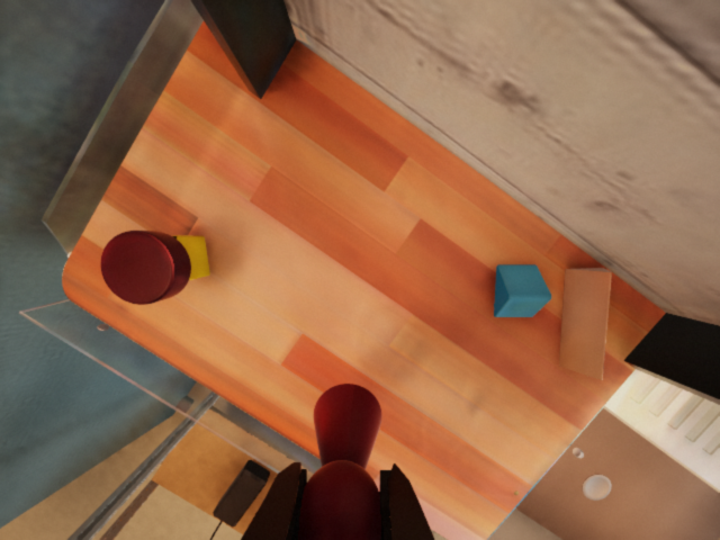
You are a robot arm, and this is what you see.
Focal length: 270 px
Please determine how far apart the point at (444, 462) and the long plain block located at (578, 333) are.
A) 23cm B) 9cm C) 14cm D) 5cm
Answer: C
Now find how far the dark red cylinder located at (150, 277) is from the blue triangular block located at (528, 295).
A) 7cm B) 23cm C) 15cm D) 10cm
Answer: B
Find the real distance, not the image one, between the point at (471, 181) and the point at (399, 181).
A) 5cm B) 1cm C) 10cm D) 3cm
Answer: A
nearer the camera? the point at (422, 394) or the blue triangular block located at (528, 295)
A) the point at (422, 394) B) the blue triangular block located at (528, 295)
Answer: B
